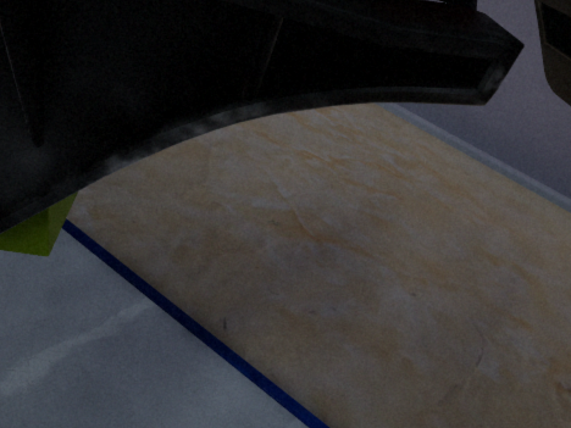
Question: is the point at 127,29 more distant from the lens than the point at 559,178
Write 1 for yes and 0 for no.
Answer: 0

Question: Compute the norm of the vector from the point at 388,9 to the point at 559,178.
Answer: about 45.5 cm

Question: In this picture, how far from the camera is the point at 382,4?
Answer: about 8.0 cm

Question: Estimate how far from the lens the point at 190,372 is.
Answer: about 18.1 cm

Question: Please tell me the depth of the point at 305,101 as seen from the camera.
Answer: about 8.2 cm

